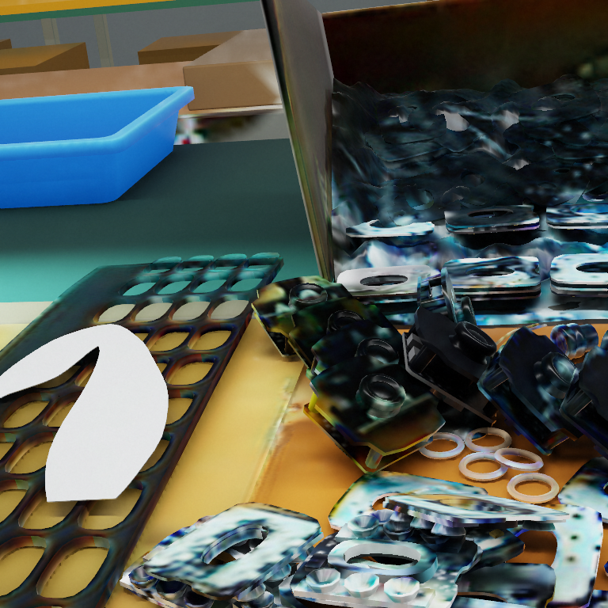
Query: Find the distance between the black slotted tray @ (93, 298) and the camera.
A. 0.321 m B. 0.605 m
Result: B
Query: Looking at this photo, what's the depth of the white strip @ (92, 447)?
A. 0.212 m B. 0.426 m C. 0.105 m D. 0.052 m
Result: B
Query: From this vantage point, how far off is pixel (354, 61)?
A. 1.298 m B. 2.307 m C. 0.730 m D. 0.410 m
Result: C
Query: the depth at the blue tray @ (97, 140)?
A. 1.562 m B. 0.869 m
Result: B
